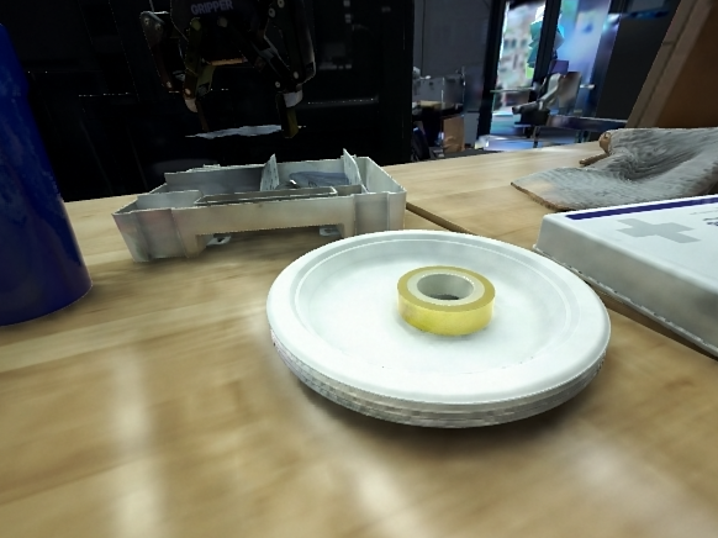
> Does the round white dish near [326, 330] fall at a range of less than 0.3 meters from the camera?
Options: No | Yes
Yes
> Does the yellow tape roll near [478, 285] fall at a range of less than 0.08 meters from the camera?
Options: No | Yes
No
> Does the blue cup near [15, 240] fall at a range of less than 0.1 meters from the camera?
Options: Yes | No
No
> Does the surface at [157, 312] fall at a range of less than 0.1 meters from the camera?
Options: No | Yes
No
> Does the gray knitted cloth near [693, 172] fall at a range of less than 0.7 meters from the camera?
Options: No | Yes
Yes
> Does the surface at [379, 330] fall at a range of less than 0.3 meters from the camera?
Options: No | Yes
Yes
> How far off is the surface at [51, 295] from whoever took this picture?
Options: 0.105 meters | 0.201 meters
0.201 meters
